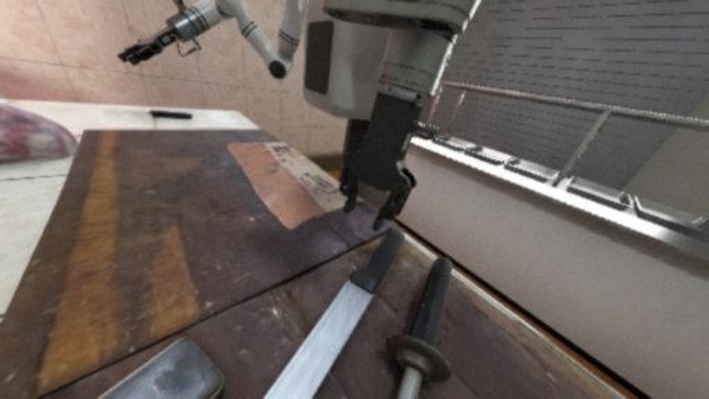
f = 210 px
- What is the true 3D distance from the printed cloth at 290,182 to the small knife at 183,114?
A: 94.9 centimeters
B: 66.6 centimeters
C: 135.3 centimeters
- B
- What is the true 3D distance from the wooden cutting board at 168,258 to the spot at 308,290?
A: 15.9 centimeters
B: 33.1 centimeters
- A
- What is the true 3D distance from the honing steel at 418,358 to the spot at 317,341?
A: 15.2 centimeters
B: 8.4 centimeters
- B
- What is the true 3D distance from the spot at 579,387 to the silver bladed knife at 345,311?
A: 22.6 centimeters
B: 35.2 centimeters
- A
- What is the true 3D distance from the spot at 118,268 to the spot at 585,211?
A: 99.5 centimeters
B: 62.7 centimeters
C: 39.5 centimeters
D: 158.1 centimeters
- D
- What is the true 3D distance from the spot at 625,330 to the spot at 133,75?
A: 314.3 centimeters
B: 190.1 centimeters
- A
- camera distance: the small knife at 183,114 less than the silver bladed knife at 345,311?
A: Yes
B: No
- B
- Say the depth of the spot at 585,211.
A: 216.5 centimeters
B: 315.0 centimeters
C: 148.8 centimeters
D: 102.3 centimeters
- D
